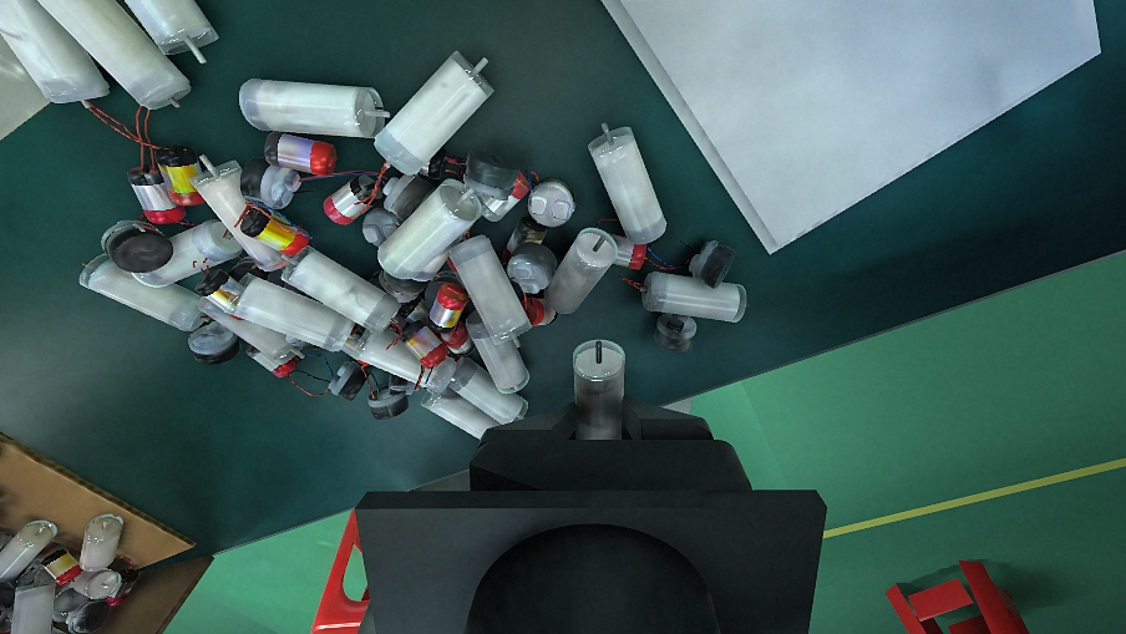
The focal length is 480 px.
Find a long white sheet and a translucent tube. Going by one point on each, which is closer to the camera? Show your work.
Long white sheet: at (1089, 26), depth ≈ 19.2 cm
Translucent tube: at (492, 284), depth ≈ 22.6 cm
Compare the depths: 19.2 < 22.6
Closer to the camera: long white sheet
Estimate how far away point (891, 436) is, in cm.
143.0
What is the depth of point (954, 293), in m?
0.27
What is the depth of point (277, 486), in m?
0.37
